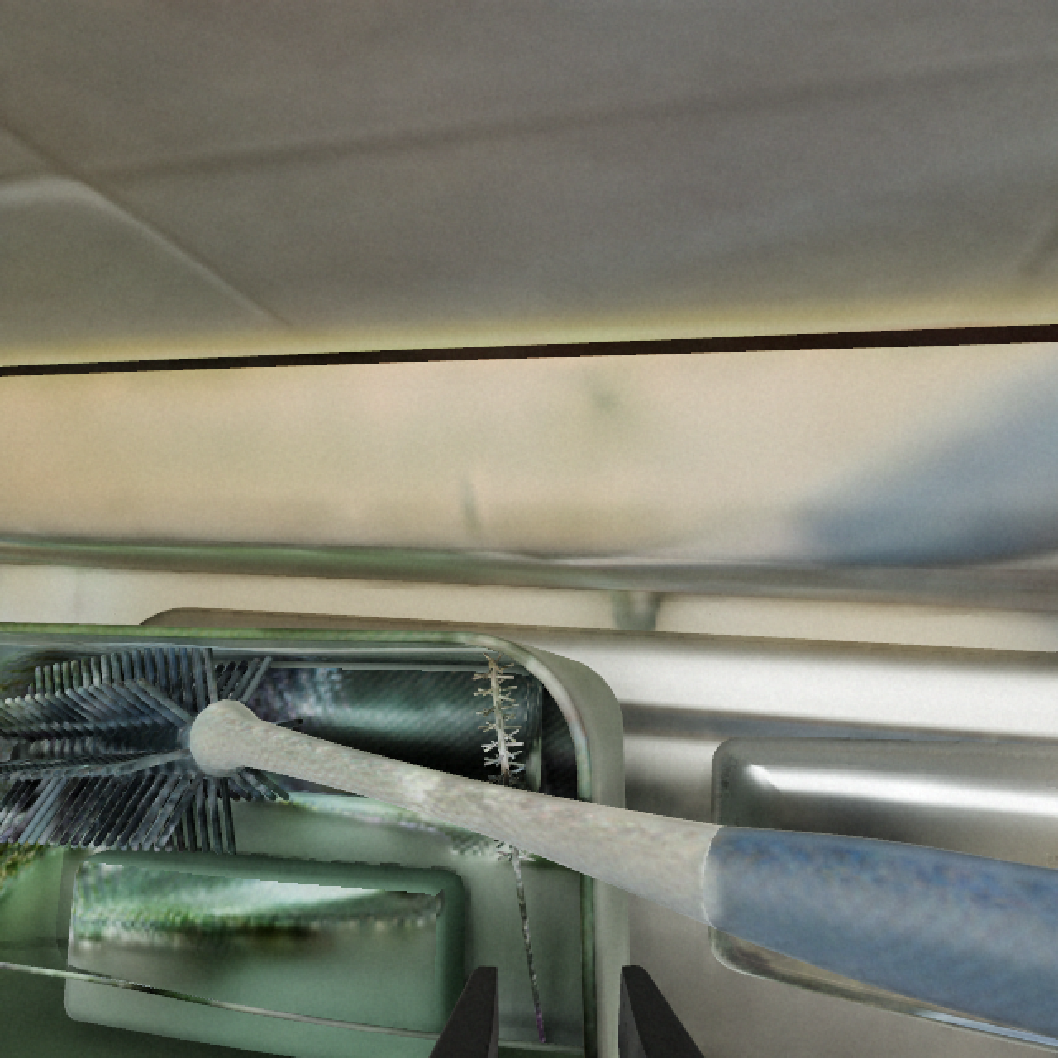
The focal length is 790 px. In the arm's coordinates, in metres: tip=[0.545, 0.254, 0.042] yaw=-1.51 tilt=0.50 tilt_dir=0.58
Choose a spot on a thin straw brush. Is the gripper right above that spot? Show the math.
Thin straw brush: at (500, 724)
Going straight down, the gripper lands at: (601, 921)
Error right in the picture ≈ -0.019 m
Error up in the picture ≈ 0.034 m
Picture right, in the arm's axes = (cos(yaw), sin(yaw)) = (cos(-1.51), sin(-1.51)) = (0.061, -0.998)
Picture up, in the arm's axes = (-sin(yaw), cos(yaw)) = (0.998, 0.061)
Move = error right * picture right + error up * picture up = -0.019 * (0.061, -0.998) + 0.034 * (0.998, 0.061) = (0.033, 0.021) m
Goal = tip + move = (0.545, 0.254) + (0.033, 0.021) = (0.578, 0.275) m
Distance to move = sqrt(0.033^2 + 0.021^2) = 0.039 m
Lined up (within 0.02 m)? 0.039 >= 0.02, so no
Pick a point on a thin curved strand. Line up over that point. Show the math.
Thin curved strand: at (66, 974)
Going straight down, the gripper lands at: (601, 921)
Error right in the picture ≈ -0.138 m
Error up in the picture ≈ -0.031 m
Picture right, in the arm's axes = (cos(yaw), sin(yaw)) = (cos(-1.51), sin(-1.51)) = (0.061, -0.998)
Picture up, in the arm's axes = (-sin(yaw), cos(yaw)) = (0.998, 0.061)
Move = error right * picture right + error up * picture up = -0.138 * (0.061, -0.998) + (-0.031) * (0.998, 0.061) = (-0.039, 0.136) m
Goal = tip + move = (0.545, 0.254) + (-0.039, 0.136) = (0.506, 0.390) m
Distance to move = sqrt((-0.039)^2 + 0.136^2) = 0.141 m
Already lined up (within 0.02 m)? 0.141 >= 0.02, so no
